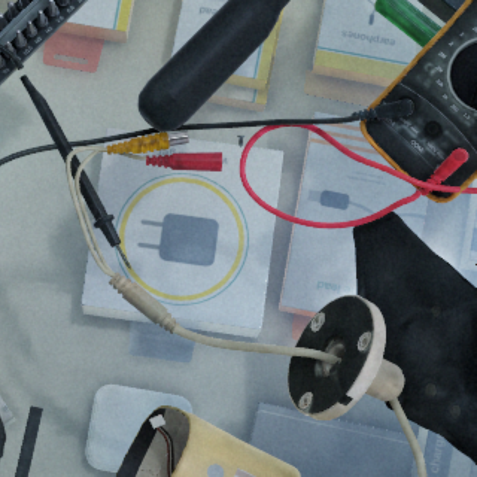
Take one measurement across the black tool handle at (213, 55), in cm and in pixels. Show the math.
Actual span ≈ 3.0 cm
Opposite edges: (193, 35), (231, 74)
Span in the image = √((231 − 193)² + (74 − 35)²) = 54 px
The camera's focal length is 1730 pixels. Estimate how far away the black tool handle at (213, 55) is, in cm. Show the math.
Depth = focal length × actual span / span in the image = 1730 × 3.0 / 54 = 96.1 cm
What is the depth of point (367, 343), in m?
0.89
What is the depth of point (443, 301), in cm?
94.5
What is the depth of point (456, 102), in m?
0.93
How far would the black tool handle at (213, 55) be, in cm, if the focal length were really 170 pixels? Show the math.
Depth = focal length × actual span / span in the image = 170 × 3.0 / 54 = 9.4 cm
